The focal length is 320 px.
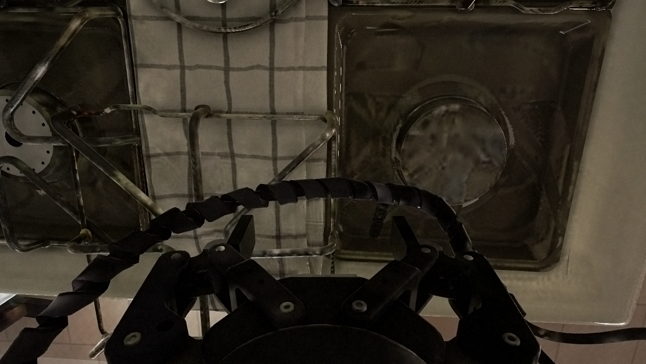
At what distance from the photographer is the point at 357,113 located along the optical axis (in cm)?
29.8

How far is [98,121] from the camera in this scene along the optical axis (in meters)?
0.313

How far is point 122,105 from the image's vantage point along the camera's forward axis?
0.831 ft

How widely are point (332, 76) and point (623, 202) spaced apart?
0.882ft

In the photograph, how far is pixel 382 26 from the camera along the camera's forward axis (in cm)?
27.6

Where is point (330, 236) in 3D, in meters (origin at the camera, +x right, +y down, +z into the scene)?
(0.006, 0.048, 0.281)

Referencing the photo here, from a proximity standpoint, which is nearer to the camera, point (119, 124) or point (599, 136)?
point (599, 136)

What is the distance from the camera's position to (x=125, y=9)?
0.270m

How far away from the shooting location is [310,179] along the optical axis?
0.163 meters

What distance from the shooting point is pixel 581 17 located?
9.88 inches

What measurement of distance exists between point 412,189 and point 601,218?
0.218m

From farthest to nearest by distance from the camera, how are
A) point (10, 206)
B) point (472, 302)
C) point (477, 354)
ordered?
point (10, 206), point (472, 302), point (477, 354)

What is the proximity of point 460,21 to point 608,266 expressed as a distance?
25.2 cm

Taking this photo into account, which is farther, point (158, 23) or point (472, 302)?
point (158, 23)

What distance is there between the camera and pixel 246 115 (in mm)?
259

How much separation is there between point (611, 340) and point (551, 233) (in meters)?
0.163

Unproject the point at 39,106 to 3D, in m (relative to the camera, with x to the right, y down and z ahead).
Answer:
(-0.254, -0.067, 0.288)
